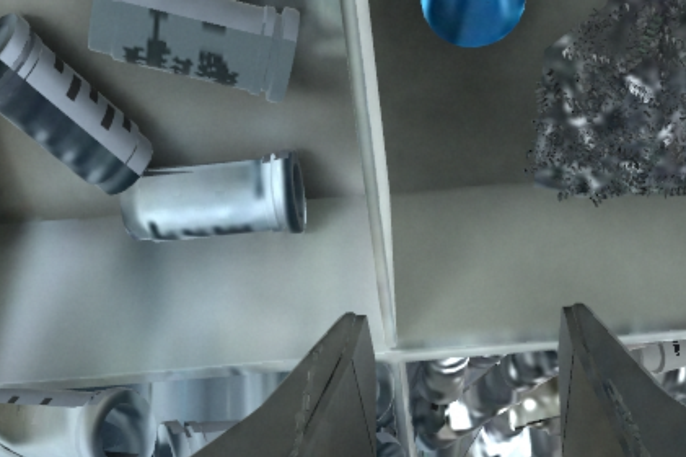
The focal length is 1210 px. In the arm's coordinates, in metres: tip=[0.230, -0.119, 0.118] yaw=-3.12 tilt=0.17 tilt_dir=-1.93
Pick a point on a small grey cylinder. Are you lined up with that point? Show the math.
Small grey cylinder: pixel (36, 72)
Spot straight below the gripper: (430, 1)
Gap right in the image ≈ -0.061 m
Gap up in the image ≈ -0.003 m
Image right, in the arm's axes = (cos(yaw), sin(yaw)) = (cos(-3.12), sin(-3.12)) = (-1.000, -0.022)
Image up, in the arm's axes = (-sin(yaw), cos(yaw)) = (0.022, -1.000)
Move = gap right * image right + gap up * image up = -0.061 * (-1.000, -0.022) + (-0.003) * (0.022, -1.000) = (0.061, 0.004) m
Target = tip + move = (0.230, -0.119) + (0.061, 0.004) = (0.291, -0.115) m
Length of the move = sqrt(0.061^2 + 0.004^2) = 0.061 m
Lined up (within 0.02 m)? 0.061 >= 0.02, so no
